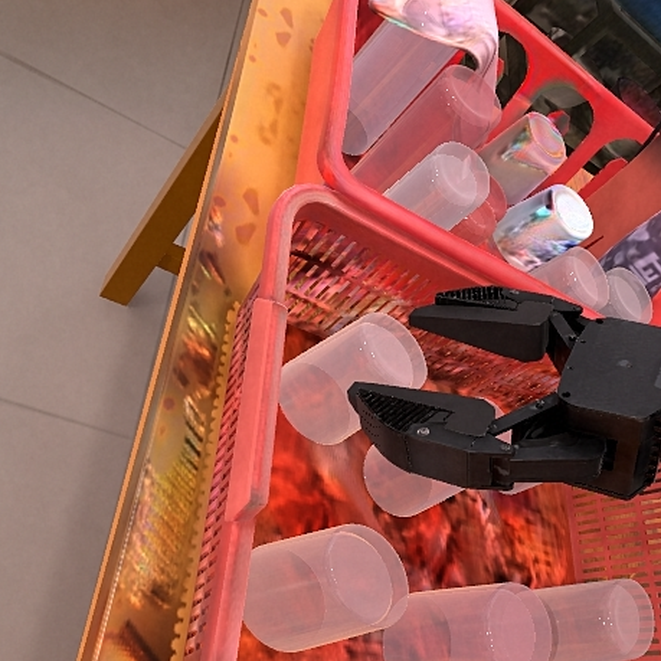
| the point at [337, 114] z distance from camera | 43.7cm |
| depth excess of the point at [604, 513] over the translucent cup located at [478, 651] | 19.0cm |
| depth gap the point at [612, 229] vs the point at [252, 354] | 37.6cm |
| estimated depth of the point at [575, 318] | 40.0cm |
| estimated depth of the point at [234, 373] | 42.8cm |
| range the translucent cup located at [478, 651] to the point at [252, 354] | 20.4cm |
| straight-line distance the point at [575, 318] to the point at [563, 396] | 9.6cm |
